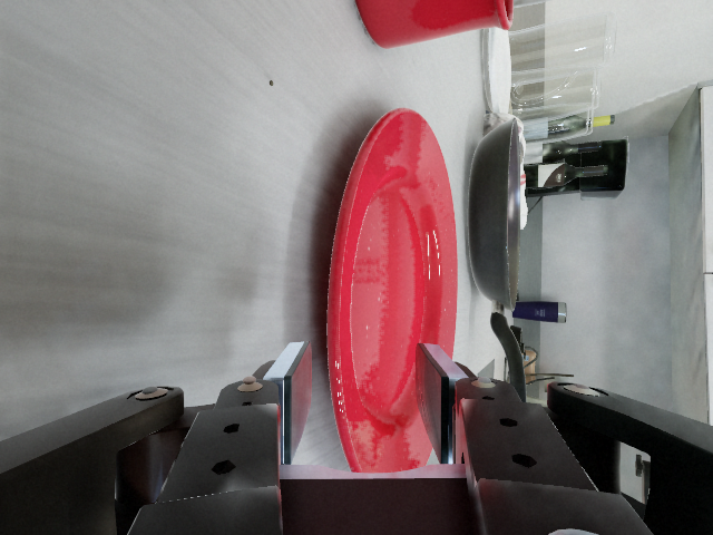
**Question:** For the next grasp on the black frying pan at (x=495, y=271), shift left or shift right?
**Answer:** Right.

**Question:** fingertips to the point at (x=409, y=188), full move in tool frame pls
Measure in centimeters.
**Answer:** 4.0 cm right, then 8.8 cm up, then 17.2 cm forward.

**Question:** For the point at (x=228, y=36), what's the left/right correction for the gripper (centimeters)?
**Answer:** 4.7 cm left.

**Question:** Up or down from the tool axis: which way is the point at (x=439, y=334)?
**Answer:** Down.

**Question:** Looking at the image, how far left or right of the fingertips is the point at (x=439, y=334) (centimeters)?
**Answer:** 7.7 cm right.

